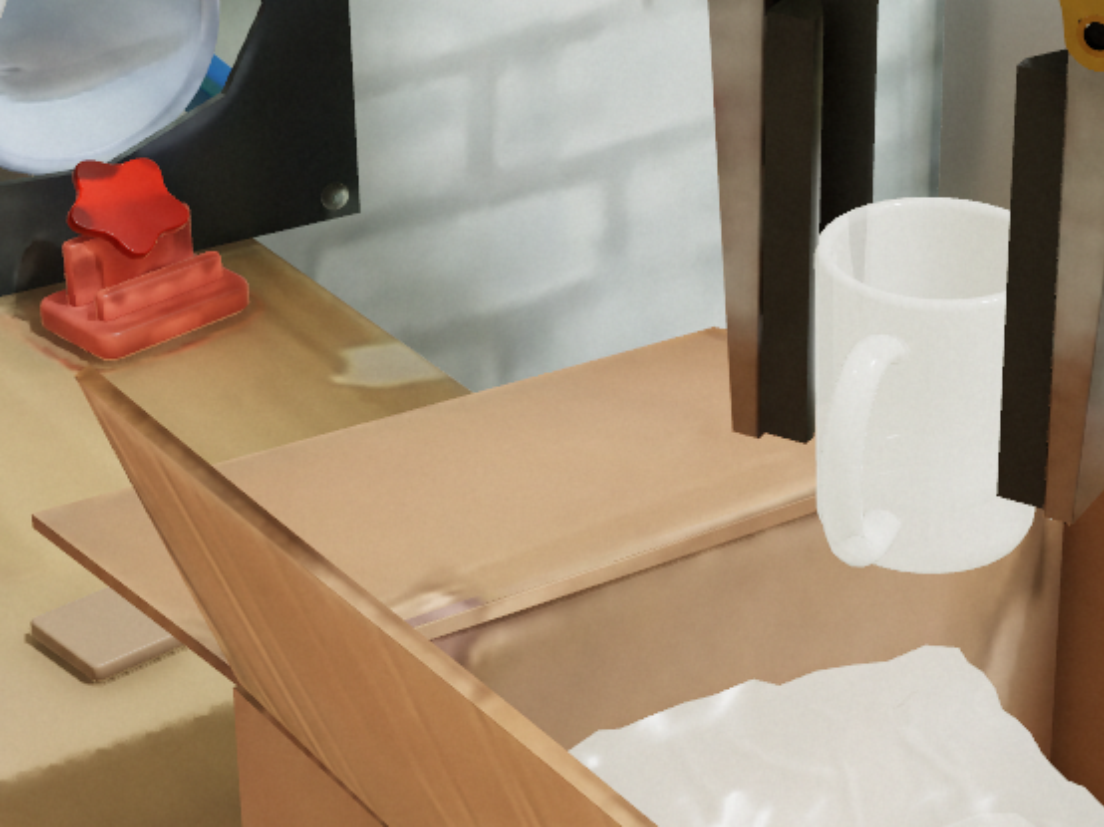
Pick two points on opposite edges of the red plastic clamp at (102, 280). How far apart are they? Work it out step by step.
Actual size ≈ 4.8 cm
Edge pixels: (44, 325), (189, 214)
Size in the image = sqrt((189 - 44)^2 + (325 - 214)^2) = 183 px
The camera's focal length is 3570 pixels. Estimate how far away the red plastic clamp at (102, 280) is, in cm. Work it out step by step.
Depth = focal length * actual size / size in the image = 3570 * 4.8 / 183 = 93.6 cm
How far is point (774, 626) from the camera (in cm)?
69.2
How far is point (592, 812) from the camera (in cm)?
45.4
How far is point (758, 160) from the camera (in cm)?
50.4
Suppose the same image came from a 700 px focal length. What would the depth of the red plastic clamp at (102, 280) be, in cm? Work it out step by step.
Depth = focal length * actual size / size in the image = 700 * 4.8 / 183 = 18.4 cm
